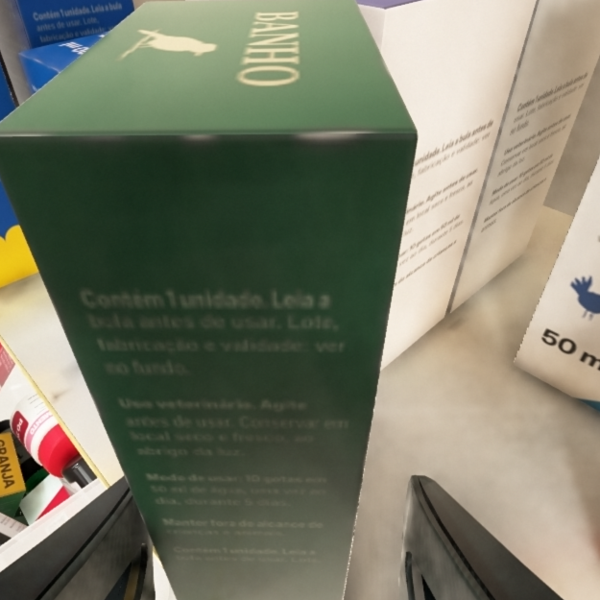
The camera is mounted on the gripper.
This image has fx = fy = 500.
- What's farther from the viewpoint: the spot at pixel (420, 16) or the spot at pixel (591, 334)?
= spot at pixel (591, 334)
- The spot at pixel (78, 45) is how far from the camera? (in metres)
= 0.136
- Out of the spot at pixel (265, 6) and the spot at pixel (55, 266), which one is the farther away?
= spot at pixel (265, 6)
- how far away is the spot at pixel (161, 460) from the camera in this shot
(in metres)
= 0.062
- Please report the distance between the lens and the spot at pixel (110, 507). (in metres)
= 0.074
